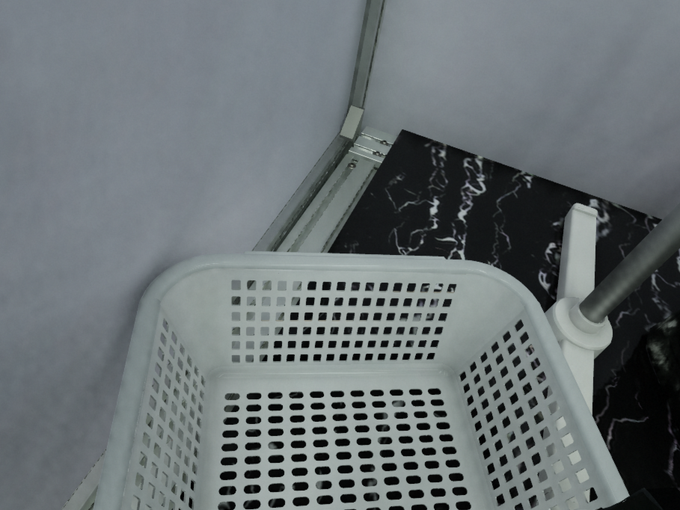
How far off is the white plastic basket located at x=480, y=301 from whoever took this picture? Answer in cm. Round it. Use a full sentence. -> From the viewpoint of this photo, the white plastic basket located at x=480, y=301 is 36 cm away.
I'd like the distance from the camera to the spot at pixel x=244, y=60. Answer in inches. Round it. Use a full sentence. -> The spot at pixel x=244, y=60 is at a depth of 13 in.
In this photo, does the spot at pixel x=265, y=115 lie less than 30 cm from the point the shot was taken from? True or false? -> False
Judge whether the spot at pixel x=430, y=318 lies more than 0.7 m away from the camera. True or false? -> False
